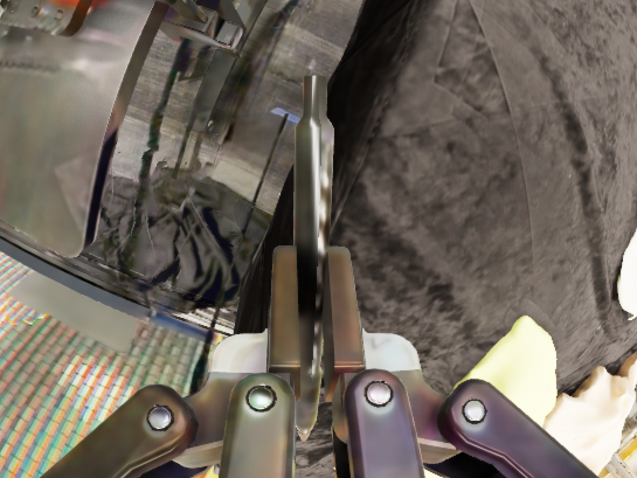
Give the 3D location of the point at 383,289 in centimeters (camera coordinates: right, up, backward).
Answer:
(3.3, -2.5, -15.1)

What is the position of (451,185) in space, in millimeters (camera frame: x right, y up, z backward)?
(62, 24, -133)

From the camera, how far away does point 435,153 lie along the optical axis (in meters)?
0.13

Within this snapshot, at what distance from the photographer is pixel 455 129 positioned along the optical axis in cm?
12.4

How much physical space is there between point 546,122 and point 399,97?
0.09 m

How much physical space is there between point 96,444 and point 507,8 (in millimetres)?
205

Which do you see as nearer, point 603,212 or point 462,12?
point 462,12

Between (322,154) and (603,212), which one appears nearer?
(322,154)

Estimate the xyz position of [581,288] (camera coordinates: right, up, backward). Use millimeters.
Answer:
(195, -37, -171)

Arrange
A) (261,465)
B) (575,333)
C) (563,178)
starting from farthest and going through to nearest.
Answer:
(575,333) > (563,178) > (261,465)

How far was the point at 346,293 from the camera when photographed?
0.234 feet

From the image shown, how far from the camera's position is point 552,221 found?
146mm

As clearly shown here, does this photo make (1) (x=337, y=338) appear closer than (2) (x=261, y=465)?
No

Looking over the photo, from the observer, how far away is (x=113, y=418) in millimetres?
41

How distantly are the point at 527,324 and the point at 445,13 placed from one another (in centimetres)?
17.8

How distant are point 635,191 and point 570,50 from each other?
0.13m

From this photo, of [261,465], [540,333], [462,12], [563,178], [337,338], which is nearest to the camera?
[261,465]

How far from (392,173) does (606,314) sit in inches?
10.25

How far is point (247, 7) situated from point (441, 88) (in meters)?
0.93

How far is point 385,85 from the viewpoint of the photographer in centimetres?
12.7

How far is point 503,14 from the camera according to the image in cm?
10.1

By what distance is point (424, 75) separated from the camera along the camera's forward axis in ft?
0.37

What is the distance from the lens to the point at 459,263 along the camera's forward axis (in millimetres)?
148
